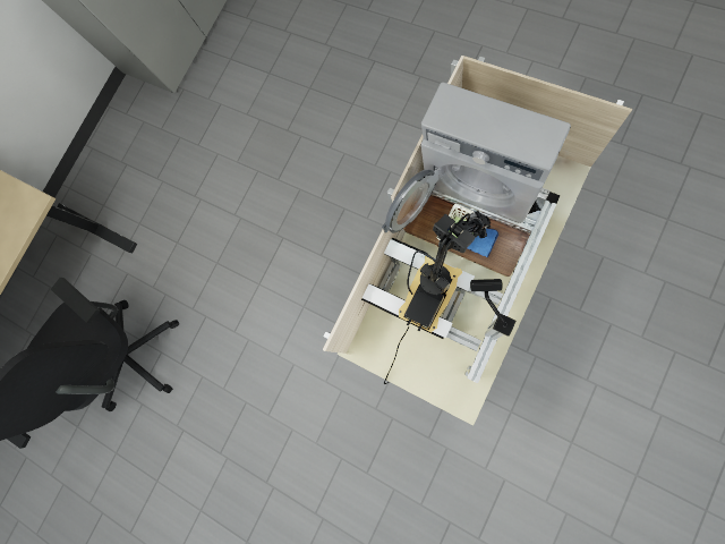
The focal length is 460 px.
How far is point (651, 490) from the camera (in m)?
2.122
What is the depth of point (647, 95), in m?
2.474
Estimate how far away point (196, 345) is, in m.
2.670
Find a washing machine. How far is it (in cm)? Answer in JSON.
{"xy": [521, 135], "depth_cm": 121.0}
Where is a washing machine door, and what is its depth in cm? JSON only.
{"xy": [403, 206], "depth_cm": 144.0}
